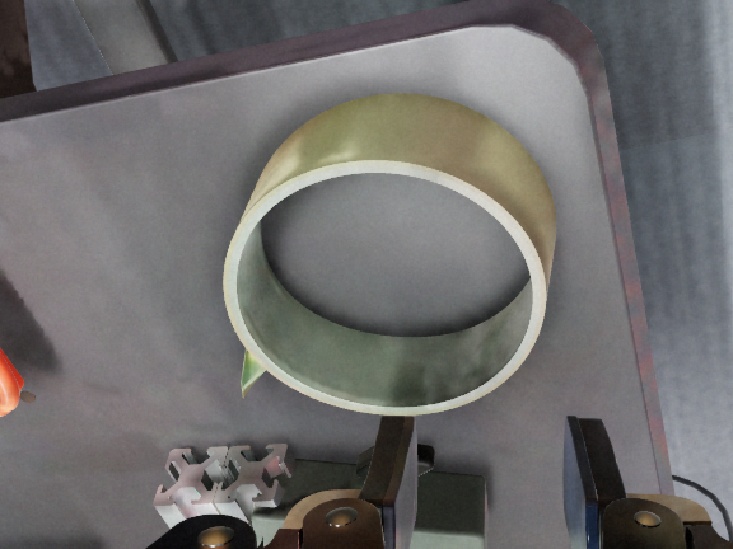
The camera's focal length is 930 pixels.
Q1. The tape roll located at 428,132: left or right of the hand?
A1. left

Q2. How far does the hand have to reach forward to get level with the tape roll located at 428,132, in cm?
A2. ~4.8cm

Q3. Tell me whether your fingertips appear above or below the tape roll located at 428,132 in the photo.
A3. below

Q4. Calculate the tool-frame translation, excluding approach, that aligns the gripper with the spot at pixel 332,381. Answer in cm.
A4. left by 4.2cm / down by 1.3cm

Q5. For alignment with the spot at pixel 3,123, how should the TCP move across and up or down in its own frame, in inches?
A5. left by 4.8in / up by 2.3in

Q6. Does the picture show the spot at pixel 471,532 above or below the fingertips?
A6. below

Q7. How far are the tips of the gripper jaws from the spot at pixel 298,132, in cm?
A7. ~9.5cm

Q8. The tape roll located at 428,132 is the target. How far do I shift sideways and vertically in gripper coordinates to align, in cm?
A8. left by 1.4cm / up by 5.9cm

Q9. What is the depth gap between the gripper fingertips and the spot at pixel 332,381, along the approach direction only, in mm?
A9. ~69mm

